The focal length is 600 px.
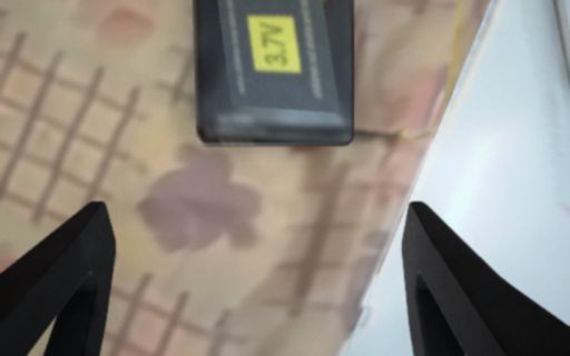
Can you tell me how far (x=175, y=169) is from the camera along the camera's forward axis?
185 mm

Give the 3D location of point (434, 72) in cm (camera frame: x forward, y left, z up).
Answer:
(18.7, -4.7, 3.3)

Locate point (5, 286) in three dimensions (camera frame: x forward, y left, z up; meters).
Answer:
(0.090, 0.042, -0.016)

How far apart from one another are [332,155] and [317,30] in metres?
0.038

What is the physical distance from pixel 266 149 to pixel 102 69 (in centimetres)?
5.7

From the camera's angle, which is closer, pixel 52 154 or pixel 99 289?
pixel 99 289

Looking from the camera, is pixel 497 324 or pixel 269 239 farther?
pixel 269 239

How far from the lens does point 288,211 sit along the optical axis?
0.604 ft

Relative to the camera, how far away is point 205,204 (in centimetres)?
18.4

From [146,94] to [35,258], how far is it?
9.6 centimetres

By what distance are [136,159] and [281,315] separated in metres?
0.065

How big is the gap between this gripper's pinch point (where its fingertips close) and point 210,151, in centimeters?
6.2

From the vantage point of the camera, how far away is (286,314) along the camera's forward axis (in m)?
0.182

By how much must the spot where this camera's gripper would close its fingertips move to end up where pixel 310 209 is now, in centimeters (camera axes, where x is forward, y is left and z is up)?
(5.6, -1.3, 0.0)

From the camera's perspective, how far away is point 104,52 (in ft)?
0.616

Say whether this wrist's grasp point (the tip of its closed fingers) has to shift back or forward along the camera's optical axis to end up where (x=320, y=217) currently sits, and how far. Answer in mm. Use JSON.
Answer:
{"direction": "forward", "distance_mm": 56}

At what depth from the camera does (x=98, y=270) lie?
120 mm

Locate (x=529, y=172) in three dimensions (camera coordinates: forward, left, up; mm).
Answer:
(186, -76, 2)

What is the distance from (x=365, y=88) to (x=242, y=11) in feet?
0.147

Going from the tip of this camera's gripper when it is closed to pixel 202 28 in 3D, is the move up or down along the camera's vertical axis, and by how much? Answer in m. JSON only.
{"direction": "up", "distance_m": 0.055}

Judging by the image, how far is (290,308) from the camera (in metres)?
0.182

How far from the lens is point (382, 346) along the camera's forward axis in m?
0.182

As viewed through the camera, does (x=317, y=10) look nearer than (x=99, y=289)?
No

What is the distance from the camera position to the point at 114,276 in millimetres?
183

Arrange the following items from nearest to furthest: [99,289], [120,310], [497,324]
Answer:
[497,324], [99,289], [120,310]

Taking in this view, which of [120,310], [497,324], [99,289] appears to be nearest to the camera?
[497,324]

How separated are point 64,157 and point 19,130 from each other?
0.054ft
